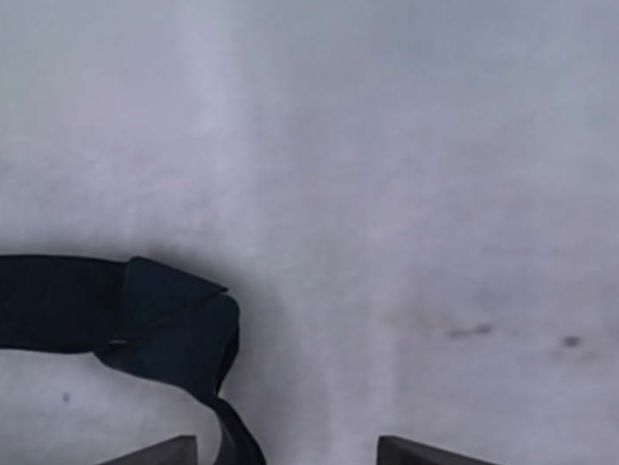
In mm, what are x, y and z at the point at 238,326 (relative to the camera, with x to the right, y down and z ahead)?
(-11, 15, 107)

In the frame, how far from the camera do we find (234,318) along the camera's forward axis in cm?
10.3

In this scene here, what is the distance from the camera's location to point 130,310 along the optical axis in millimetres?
108

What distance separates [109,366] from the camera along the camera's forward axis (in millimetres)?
109

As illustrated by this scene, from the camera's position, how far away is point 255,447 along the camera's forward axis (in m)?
0.105

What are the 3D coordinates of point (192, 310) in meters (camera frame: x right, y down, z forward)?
(-0.018, 0.012, 0.104)

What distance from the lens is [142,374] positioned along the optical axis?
0.103 m

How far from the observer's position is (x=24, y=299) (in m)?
0.108

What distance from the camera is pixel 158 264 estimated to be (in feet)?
0.368

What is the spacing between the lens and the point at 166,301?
10.6 centimetres

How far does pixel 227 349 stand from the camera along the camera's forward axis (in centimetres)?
10.5
